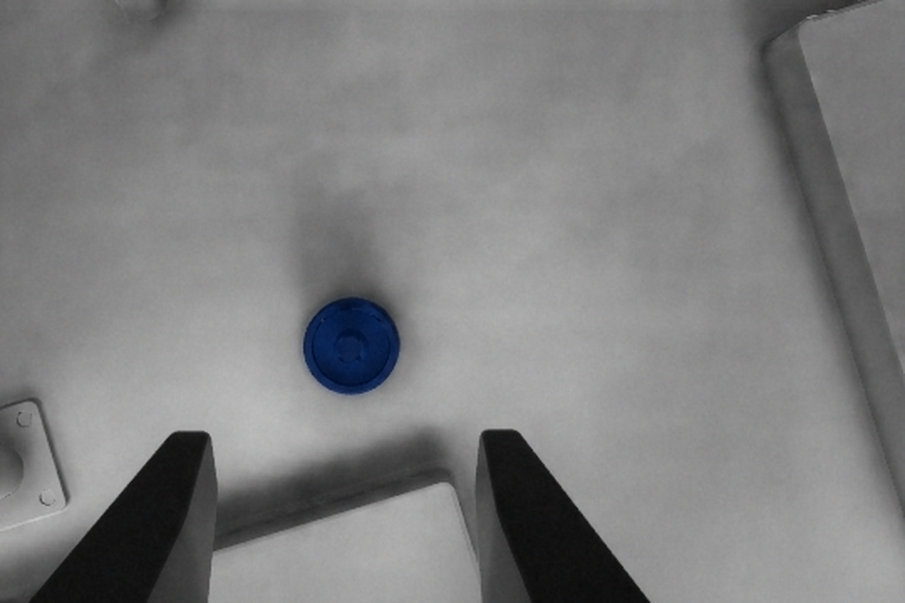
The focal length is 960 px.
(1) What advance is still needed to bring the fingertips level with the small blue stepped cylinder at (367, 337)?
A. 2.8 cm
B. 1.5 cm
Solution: A
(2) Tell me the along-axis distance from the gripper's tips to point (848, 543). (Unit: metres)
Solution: 0.019 m
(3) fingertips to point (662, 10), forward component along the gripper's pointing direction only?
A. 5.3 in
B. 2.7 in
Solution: B
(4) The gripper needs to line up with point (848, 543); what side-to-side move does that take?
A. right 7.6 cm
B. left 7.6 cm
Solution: A
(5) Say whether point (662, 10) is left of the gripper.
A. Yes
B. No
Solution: B
